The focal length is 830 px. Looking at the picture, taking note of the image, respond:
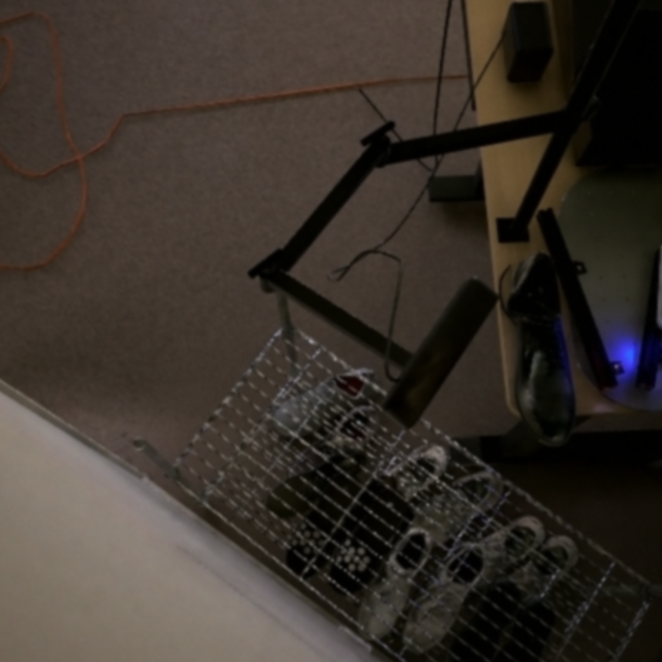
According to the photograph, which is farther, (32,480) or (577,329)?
(577,329)

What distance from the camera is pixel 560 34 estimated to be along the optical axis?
1568 mm

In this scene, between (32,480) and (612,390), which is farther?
(612,390)

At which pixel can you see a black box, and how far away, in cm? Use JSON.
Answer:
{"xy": [531, 30], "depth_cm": 148.0}

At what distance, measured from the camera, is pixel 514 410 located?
1382mm

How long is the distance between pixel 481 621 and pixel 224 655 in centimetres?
167.6

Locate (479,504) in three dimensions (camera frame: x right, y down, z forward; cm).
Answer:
(38.4, 45.0, 216.5)

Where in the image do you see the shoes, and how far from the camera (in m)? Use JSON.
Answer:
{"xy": [537, 365], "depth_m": 1.323}

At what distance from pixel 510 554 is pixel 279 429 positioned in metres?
0.681

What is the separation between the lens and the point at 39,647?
0.657 ft

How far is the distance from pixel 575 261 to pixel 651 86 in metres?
0.324

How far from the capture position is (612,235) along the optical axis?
146.4 cm

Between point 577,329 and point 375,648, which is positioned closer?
point 577,329

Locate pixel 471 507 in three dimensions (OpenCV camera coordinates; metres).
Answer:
(0.356, 0.446, 2.110)

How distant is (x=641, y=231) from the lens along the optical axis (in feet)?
4.811

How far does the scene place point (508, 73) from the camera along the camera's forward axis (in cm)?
153.4

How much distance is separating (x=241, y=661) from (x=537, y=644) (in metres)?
1.677

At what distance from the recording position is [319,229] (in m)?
1.045

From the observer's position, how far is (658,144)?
1.440m
